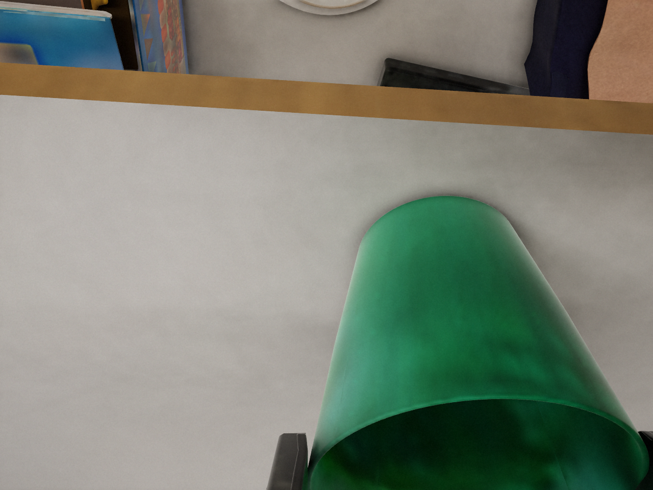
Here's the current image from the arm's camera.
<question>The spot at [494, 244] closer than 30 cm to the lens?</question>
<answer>yes</answer>
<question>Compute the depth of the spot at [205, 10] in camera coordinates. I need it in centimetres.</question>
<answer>68.0 cm</answer>
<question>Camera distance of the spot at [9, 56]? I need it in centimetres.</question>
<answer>49.6 cm</answer>
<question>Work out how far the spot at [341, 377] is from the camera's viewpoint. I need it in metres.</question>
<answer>0.153 m</answer>
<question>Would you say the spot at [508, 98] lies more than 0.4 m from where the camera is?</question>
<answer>no</answer>
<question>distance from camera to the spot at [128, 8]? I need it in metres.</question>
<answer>0.516 m</answer>
